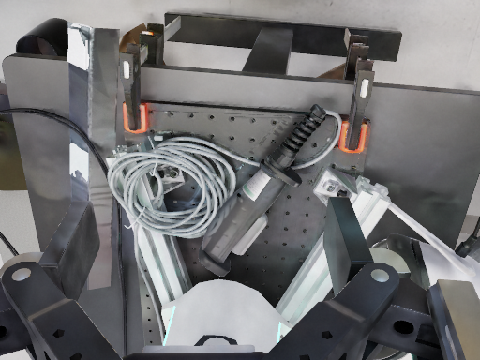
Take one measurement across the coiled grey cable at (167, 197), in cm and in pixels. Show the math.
Physical size ≈ 12.1 cm
Endpoints: (162, 234), (177, 142)
Apparent size = sqrt((177 - 162)^2 + (234 - 142)^2) = 93 px
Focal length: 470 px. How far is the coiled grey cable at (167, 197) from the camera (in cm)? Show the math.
Distance from the camera = focal length * physical size / apparent size = 470 * 12.1 / 93 = 61.2 cm
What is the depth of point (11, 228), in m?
1.627
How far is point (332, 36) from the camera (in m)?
1.135
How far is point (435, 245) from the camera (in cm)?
52.0
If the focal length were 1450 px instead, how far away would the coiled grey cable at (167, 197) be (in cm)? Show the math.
Distance from the camera = focal length * physical size / apparent size = 1450 * 12.1 / 93 = 188.7 cm
